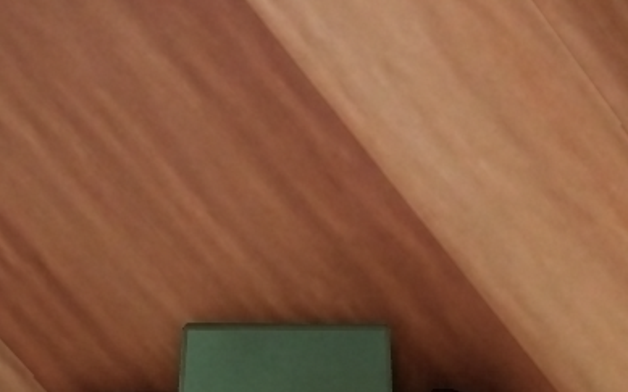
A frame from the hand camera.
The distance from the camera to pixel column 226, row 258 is 135 mm.
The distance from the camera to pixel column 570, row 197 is 133 mm.
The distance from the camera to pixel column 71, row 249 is 135 mm.
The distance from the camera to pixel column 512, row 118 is 130 mm.
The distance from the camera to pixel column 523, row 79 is 128 mm.
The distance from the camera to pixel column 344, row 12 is 125 mm.
